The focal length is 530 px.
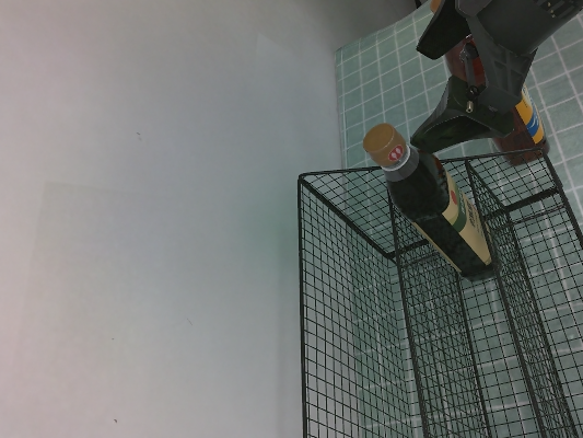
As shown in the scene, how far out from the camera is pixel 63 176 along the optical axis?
0.424 meters

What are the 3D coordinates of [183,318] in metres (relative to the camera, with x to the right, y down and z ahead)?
(-0.098, 0.089, 0.475)

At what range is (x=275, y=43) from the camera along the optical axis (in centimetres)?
87.9

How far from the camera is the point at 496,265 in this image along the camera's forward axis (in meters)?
0.484

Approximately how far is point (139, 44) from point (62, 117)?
166mm

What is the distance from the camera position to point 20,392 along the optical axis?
334 millimetres

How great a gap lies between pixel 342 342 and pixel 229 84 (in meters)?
0.372

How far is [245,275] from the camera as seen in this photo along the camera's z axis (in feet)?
1.888

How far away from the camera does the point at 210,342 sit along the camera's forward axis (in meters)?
0.493

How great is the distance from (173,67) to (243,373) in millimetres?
351

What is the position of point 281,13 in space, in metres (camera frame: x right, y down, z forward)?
(-0.018, -0.370, 0.953)

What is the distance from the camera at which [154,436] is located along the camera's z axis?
405 millimetres

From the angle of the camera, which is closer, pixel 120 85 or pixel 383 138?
pixel 383 138

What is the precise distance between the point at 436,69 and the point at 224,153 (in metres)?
0.452

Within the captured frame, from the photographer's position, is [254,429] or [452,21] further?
[254,429]

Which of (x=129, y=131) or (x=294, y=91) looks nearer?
(x=129, y=131)

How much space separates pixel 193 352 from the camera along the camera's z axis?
18.50 inches
